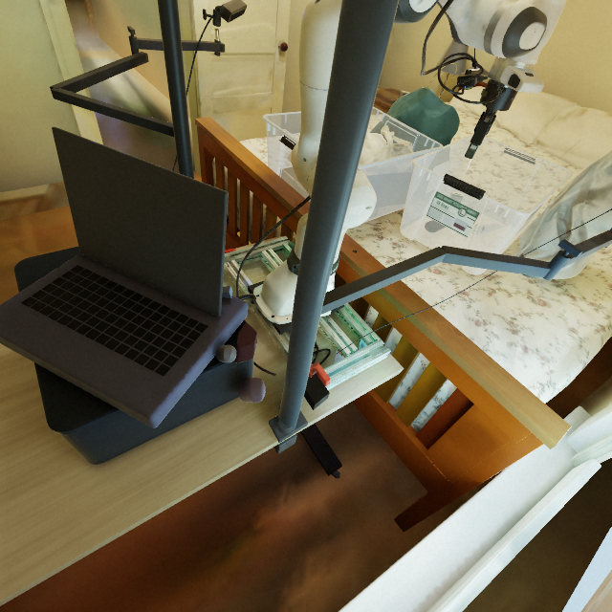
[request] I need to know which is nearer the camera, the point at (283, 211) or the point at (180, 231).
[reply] the point at (180, 231)
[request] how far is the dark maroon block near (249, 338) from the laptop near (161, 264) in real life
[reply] 204 mm
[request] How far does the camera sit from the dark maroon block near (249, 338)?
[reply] 670 mm
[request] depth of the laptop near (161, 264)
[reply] 645 mm
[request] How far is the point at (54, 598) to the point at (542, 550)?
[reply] 1682 mm
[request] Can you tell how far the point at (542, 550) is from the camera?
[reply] 1378 mm
